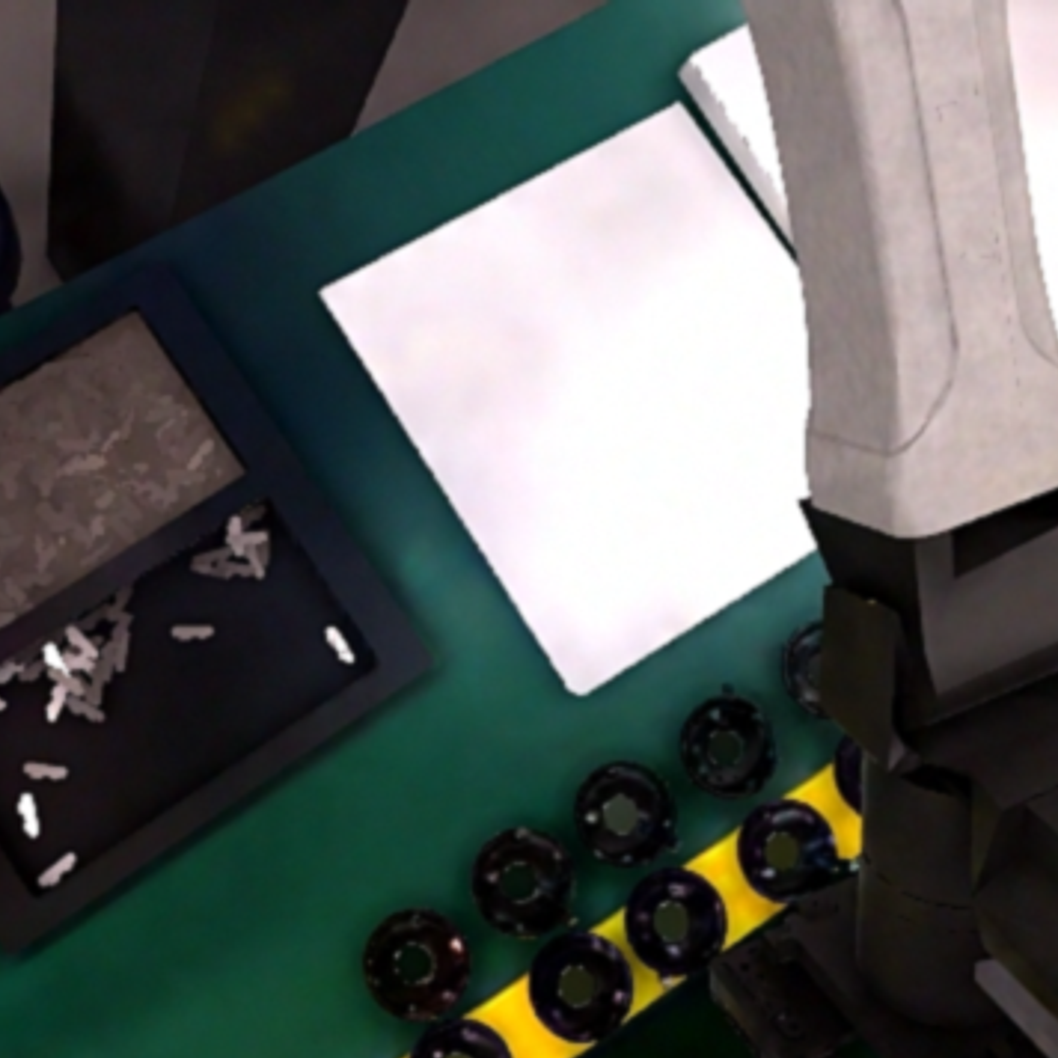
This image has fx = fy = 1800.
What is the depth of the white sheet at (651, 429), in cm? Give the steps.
Physical size ≈ 20.2 cm
Endpoints: (503, 193), (751, 588)
Size in the image = √((751 − 503)² + (588 − 193)²) = 466 px
Distance from the camera = focal length × physical size ÷ size in the image = 1800 × 20.2 ÷ 466 = 78.0 cm
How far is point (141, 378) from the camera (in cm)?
73.7
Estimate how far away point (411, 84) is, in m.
1.619
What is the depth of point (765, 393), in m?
0.793
